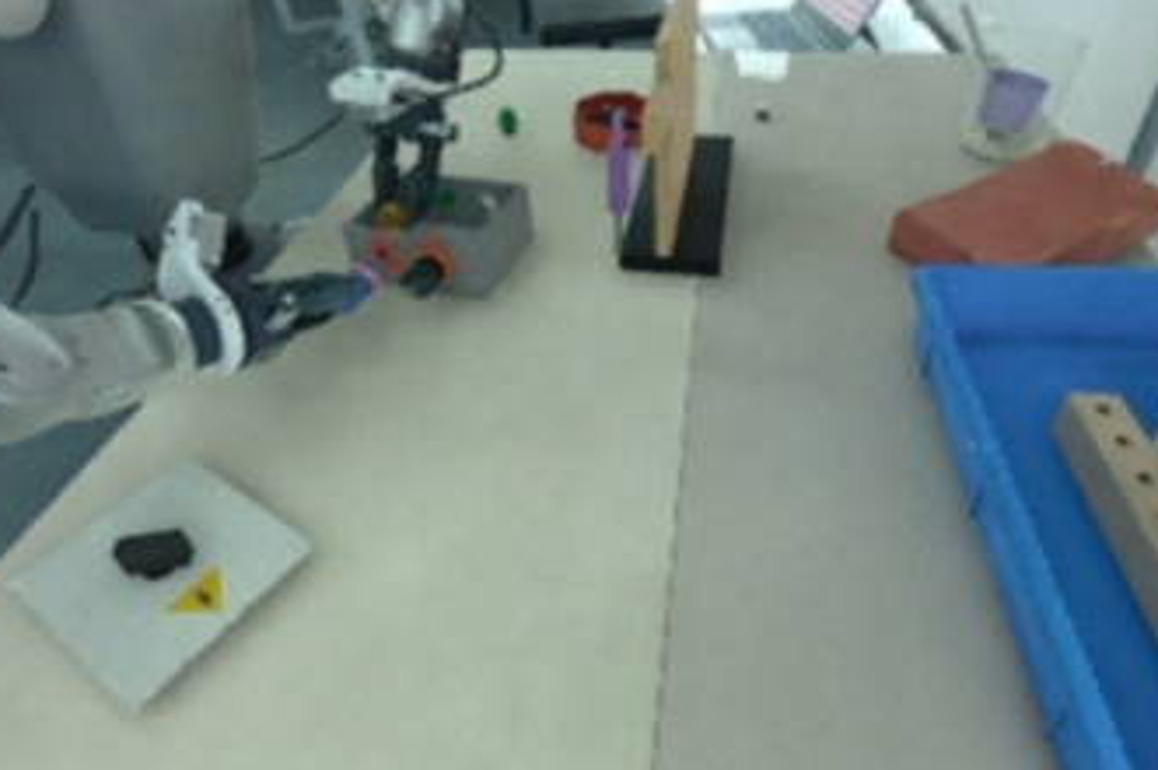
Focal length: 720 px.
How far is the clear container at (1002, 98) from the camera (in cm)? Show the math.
True size ≈ 15.2 cm
Endpoints: (983, 156), (1027, 24)
Size in pixels = √((1027 - 983)² + (156 - 24)²) = 139 px
Distance = focal length × true size / size in pixels = 720 × 15.2 / 139 = 78.7 cm
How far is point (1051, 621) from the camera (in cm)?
32.1
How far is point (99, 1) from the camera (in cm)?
49.3
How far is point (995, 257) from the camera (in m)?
0.579
